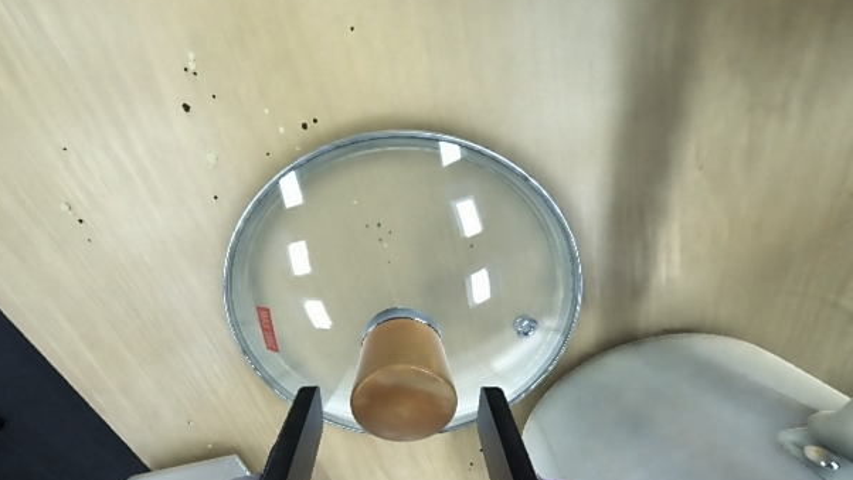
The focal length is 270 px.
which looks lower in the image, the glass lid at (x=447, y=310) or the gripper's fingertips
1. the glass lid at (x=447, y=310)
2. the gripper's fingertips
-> 2. the gripper's fingertips
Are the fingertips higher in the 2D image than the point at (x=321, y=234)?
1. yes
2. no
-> 2. no
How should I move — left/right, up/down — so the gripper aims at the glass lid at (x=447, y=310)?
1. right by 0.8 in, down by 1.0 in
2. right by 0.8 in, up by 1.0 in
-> 2. right by 0.8 in, up by 1.0 in
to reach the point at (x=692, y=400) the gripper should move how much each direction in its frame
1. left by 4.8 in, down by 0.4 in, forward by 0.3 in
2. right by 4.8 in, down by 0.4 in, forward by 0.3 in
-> 2. right by 4.8 in, down by 0.4 in, forward by 0.3 in
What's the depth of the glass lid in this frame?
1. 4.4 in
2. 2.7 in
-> 1. 4.4 in
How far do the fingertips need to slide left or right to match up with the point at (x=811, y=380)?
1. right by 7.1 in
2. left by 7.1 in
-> 1. right by 7.1 in
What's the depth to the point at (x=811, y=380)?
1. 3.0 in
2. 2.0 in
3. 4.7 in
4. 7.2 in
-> 3. 4.7 in
